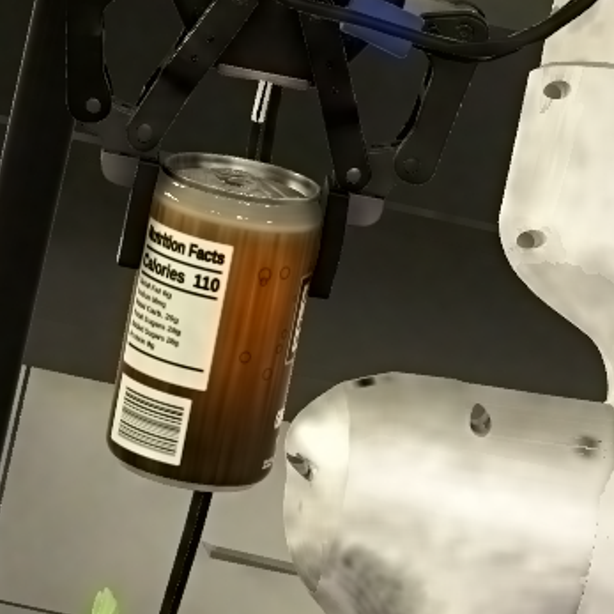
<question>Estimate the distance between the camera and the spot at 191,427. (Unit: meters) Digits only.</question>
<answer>1.6</answer>
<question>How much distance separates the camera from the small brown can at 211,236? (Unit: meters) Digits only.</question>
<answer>1.6</answer>
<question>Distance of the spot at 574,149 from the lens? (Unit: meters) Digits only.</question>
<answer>2.0</answer>
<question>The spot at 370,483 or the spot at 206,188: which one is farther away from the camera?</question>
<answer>spot at 370,483</answer>
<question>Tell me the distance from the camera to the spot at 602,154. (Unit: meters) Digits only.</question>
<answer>2.0</answer>
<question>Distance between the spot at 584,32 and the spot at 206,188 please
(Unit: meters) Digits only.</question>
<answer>0.5</answer>
